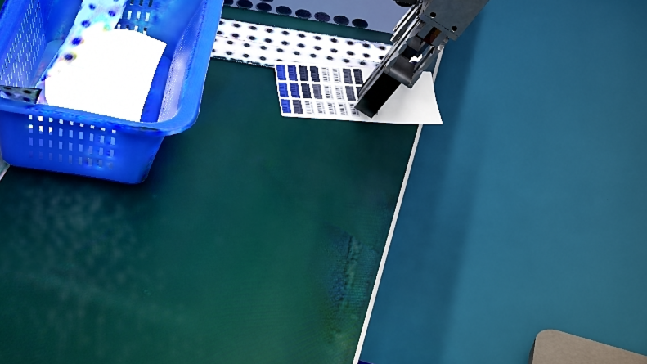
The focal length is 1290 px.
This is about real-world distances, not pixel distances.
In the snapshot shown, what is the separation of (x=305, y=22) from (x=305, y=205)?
0.296 metres

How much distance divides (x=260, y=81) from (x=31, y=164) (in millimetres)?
265

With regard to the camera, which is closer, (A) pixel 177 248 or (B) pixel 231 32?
(A) pixel 177 248

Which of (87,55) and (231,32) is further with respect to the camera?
(231,32)

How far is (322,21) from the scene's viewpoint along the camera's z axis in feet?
4.523

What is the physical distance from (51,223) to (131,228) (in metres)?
0.066

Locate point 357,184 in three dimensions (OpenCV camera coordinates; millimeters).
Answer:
(31, 2, 1184)

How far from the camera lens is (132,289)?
3.384ft

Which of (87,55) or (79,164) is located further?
(87,55)

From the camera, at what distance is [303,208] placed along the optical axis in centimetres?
114.4

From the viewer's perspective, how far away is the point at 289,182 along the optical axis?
3.832 feet

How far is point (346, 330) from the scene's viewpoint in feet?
3.410

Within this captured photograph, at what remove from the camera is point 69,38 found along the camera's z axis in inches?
48.48

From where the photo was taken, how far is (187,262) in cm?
106.6

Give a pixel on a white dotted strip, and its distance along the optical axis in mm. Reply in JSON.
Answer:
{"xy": [244, 29], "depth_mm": 1339}

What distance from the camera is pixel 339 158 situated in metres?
1.208

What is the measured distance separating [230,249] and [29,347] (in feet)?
0.644

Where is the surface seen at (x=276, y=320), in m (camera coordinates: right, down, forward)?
(-0.038, 0.111, 1.034)
